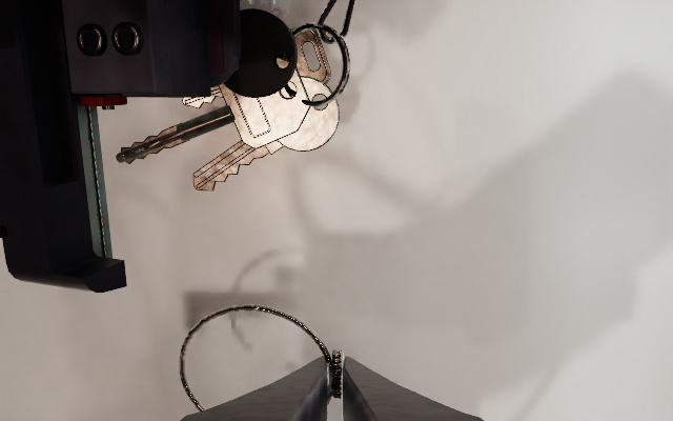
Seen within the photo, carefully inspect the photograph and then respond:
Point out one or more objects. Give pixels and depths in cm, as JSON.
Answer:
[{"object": "thin metallic ring", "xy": [334, 388], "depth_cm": 18.4}]

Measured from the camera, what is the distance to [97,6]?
9.0cm

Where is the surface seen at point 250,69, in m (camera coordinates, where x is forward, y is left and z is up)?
(0.172, 0.026, 0.042)

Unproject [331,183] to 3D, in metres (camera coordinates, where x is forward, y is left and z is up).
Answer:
(0.223, 0.002, 0.011)

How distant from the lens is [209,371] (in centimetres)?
24.5

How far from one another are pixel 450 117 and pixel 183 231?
11.5cm

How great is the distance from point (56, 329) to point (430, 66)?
0.189 meters

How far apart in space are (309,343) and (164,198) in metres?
0.085

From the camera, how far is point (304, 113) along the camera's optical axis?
0.585 ft

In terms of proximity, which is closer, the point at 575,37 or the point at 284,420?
the point at 284,420

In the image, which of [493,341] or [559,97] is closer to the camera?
[559,97]

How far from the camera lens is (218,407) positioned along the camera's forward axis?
131 millimetres

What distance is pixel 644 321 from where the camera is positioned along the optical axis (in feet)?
0.770

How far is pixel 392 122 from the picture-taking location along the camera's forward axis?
216 millimetres

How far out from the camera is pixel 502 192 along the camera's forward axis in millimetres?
222

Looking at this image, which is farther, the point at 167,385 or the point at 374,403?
the point at 167,385

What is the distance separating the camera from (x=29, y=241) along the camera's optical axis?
0.097 metres

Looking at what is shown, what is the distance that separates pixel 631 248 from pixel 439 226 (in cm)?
7.8
